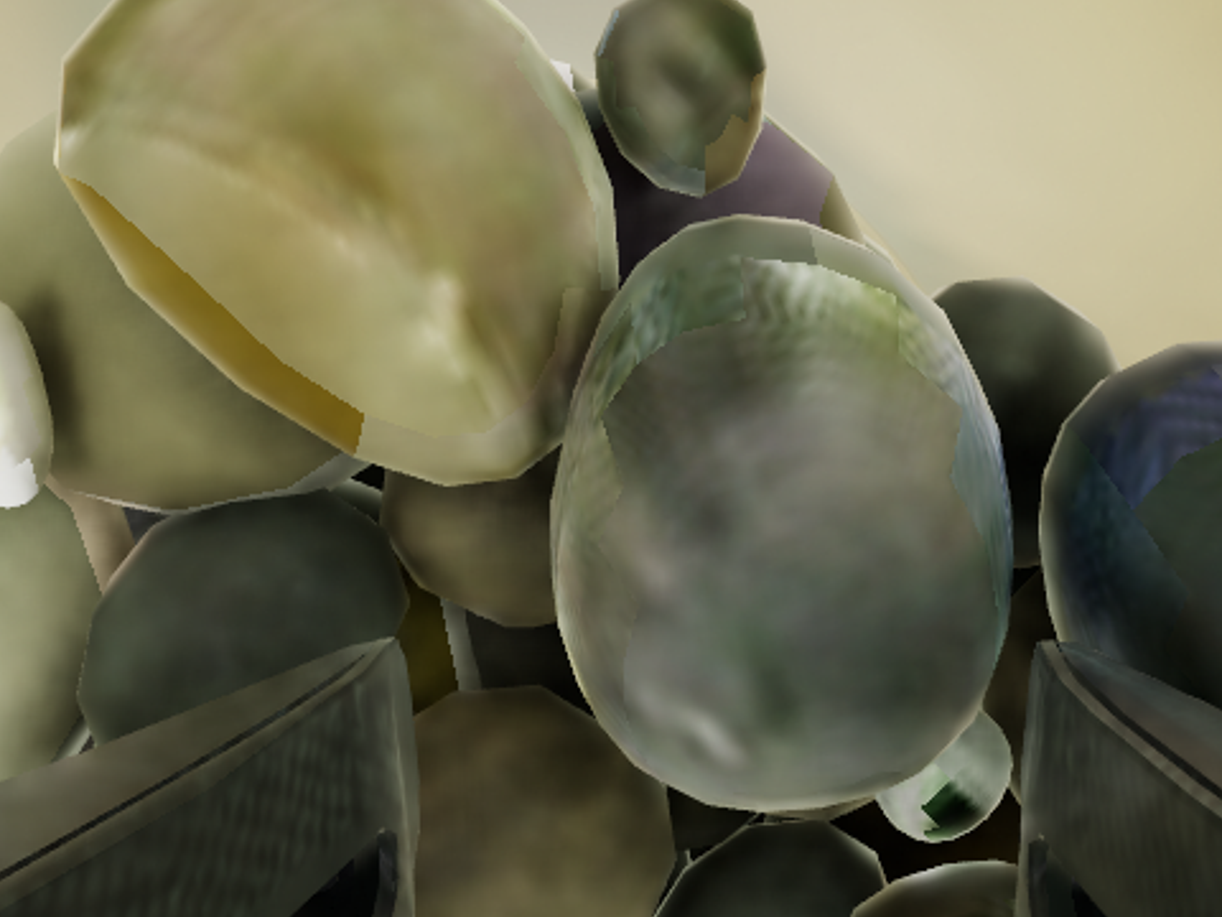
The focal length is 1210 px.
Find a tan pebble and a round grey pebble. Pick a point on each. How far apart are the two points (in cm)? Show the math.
Tan pebble: at (398, 319), depth ≈ 7.9 cm
Round grey pebble: at (747, 431), depth ≈ 7.5 cm
Gap across the image ≈ 2.4 cm
Depth gap = 7.9 - 7.5 = 0.4 cm
Distance = √(gap across the image² + depth gap²) = √(2.4² + 0.4²) = 2.4 cm
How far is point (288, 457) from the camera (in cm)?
10.1
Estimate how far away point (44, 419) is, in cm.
9.3
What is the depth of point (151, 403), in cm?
9.7
